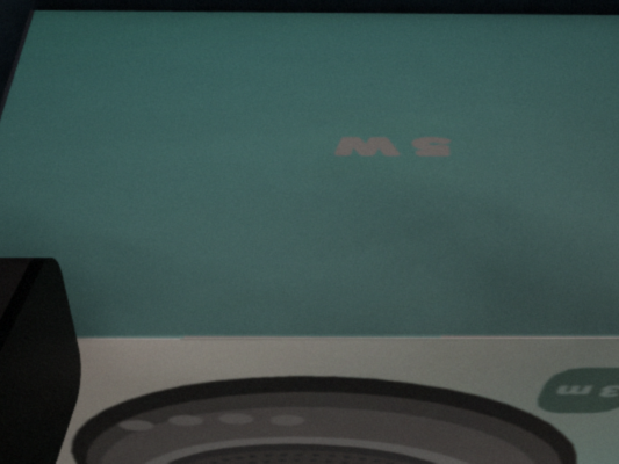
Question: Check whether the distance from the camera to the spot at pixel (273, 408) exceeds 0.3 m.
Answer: no

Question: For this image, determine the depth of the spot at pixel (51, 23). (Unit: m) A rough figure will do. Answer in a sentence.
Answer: The estimated depth of the spot at pixel (51, 23) from the camera is 0.18 m.

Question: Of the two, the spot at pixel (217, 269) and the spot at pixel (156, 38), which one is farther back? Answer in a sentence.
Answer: Of the pair the spot at pixel (217, 269) and the spot at pixel (156, 38), the one farther out is the spot at pixel (156, 38).

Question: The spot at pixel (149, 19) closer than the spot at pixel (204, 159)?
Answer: no

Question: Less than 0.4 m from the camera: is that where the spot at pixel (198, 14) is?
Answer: yes

